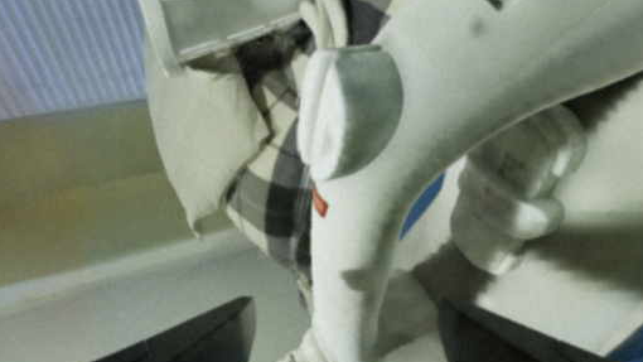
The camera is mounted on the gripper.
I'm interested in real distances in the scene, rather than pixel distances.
the point at x=327, y=198 to the point at x=362, y=198 straight line: 12 millimeters
farthest of the point at x=542, y=259 and the point at x=327, y=198: the point at x=542, y=259
the point at x=614, y=352 distance to camera: 140 millimeters
